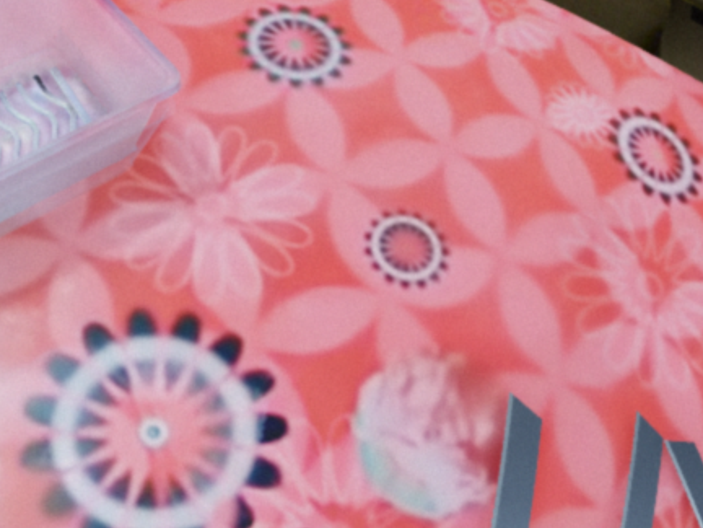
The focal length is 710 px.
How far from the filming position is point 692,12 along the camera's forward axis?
81.1cm

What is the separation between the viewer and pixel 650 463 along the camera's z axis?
29.8 cm

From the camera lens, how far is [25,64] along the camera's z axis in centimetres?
31.8

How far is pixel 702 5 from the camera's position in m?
0.564

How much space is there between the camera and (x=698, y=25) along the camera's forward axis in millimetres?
800

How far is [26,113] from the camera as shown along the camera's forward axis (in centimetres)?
30.3
